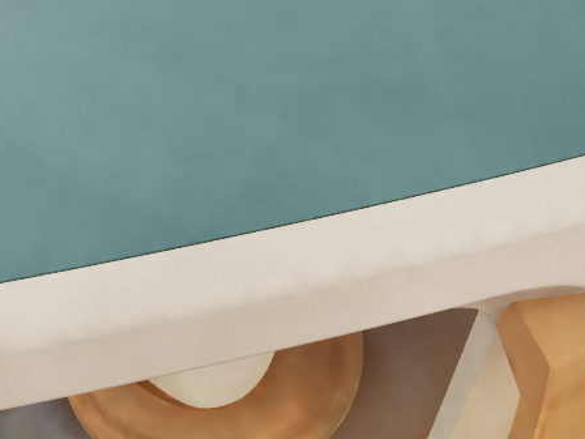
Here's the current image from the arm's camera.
Exercise: find the lateral displacement from the fingertips to point (256, 280). -> 0.003 metres to the left
my fingertips and point (197, 178): how far apart? -> roughly 0.042 metres
What's the planar correction from the current tool axis to point (270, 284)? -> 0.001 metres to the left, 0.002 metres up
How far is point (256, 280) beyond where the jaws currently end, along the gripper axis? -> roughly 0.021 metres
